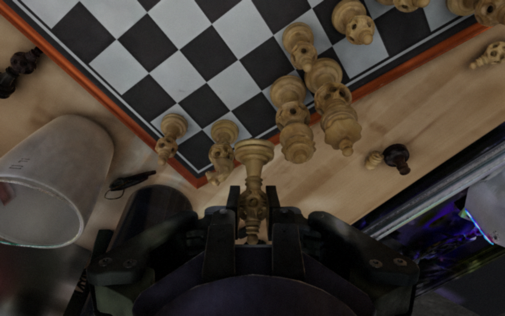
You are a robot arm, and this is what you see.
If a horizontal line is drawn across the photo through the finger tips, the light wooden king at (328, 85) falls above it.
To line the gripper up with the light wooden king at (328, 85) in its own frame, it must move 2.8 inches up.
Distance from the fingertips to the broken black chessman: 9.5 inches.
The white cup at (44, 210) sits 10.3 inches from the gripper's fingertips.
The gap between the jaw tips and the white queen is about 3.5 inches.
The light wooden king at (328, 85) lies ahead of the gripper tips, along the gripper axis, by 2.7 inches.
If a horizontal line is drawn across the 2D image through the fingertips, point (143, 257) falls below it.
